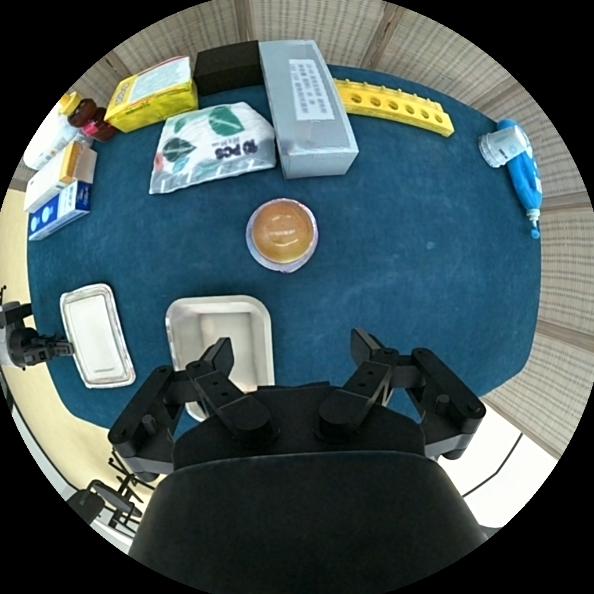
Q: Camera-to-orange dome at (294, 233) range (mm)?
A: 203mm
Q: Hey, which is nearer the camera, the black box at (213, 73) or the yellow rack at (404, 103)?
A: The black box
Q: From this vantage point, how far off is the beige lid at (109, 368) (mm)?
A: 248mm
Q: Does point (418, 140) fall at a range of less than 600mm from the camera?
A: Yes
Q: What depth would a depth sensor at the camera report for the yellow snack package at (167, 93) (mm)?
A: 152mm
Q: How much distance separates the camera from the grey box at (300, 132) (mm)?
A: 179mm
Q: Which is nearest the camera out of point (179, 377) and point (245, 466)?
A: Point (245, 466)
